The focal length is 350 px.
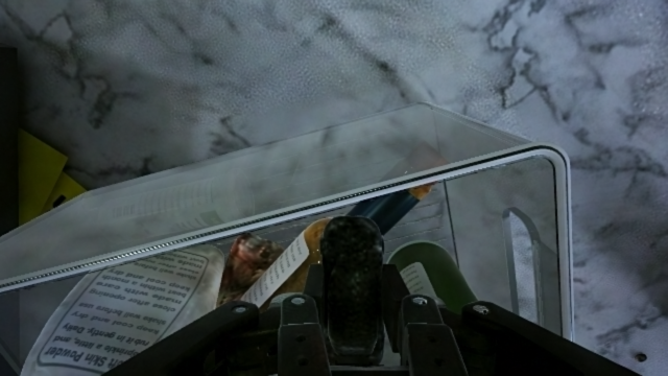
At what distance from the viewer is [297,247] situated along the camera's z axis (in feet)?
0.683

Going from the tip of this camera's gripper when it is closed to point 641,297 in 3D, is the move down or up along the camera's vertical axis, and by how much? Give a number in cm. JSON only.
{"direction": "down", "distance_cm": 4.1}

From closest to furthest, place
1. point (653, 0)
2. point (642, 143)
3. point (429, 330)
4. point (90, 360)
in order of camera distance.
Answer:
point (429, 330)
point (90, 360)
point (653, 0)
point (642, 143)

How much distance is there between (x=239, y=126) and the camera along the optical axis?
0.224 metres

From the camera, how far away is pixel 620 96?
218mm

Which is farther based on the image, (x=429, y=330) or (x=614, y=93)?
(x=614, y=93)

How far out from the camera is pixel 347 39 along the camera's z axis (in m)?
0.206

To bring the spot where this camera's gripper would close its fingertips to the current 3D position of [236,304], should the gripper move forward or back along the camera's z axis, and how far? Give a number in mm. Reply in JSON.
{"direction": "back", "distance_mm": 48}

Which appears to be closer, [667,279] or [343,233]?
[343,233]

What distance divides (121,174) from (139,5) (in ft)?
0.352

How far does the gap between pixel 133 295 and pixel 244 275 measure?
2.96 inches

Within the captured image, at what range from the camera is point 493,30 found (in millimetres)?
205

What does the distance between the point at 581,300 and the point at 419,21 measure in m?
0.248

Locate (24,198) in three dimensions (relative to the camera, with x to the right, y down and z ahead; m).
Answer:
(-0.210, 0.007, 0.235)

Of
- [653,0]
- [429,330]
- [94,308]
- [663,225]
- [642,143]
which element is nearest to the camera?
[429,330]

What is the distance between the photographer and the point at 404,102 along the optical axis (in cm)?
21.9

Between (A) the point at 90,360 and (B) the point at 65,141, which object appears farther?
(B) the point at 65,141

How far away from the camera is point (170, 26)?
0.665 feet

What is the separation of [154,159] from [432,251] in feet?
0.638

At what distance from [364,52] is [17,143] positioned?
22.5cm

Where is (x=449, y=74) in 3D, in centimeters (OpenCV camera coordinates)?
(7.1, -7.0, 21.3)

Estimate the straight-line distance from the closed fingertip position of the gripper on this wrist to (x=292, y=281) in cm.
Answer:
5.3

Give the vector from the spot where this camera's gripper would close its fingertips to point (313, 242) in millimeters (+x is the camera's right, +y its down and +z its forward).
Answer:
(-20, -13, 39)

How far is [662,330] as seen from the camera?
0.935 feet

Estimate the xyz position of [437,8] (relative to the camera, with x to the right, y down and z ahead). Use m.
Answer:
(0.060, -0.104, 0.200)

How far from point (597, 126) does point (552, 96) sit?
0.127 feet

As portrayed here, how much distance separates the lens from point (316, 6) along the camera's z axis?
20.0 centimetres
